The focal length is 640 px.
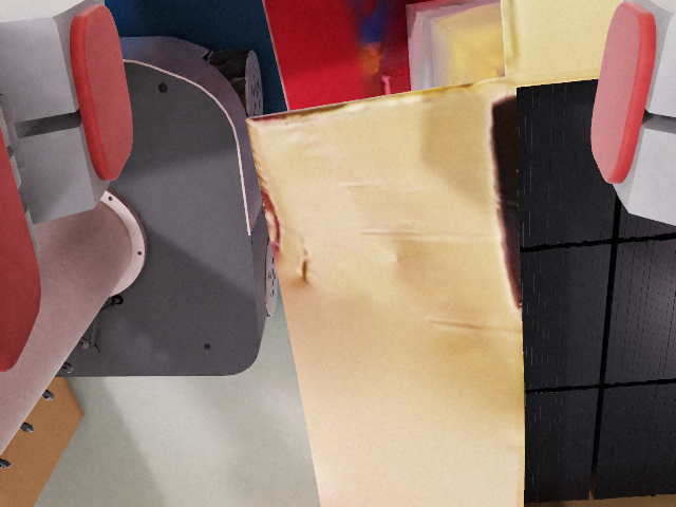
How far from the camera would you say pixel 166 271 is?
3.089 feet

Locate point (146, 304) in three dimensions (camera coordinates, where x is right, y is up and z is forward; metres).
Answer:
(-0.290, -0.078, 0.969)

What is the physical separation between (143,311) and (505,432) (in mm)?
741

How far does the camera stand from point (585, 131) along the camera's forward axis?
314 mm

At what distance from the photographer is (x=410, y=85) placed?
58.6cm

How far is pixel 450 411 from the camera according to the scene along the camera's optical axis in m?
0.355

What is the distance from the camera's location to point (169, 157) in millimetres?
861

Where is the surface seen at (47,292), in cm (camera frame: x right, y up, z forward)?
(-31.5, -4.2, 69.2)

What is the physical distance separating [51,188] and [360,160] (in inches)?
8.06

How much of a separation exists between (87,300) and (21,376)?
0.518ft

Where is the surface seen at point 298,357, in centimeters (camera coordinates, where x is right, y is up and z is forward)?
(-2.5, -6.5, 39.8)

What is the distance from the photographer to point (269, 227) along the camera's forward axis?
358 mm

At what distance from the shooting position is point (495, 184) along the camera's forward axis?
0.905 ft

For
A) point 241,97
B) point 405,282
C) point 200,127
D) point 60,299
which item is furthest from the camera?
point 241,97

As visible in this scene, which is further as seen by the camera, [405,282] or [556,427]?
[556,427]

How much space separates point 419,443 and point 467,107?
20.7 cm

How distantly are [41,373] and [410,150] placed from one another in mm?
521

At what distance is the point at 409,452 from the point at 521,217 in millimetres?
158

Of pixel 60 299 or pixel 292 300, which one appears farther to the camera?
pixel 60 299

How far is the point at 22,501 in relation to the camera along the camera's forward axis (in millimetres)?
1145

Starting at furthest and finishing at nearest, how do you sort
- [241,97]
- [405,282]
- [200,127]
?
[241,97] > [200,127] > [405,282]

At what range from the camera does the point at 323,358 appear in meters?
0.387

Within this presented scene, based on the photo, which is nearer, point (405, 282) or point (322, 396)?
point (405, 282)
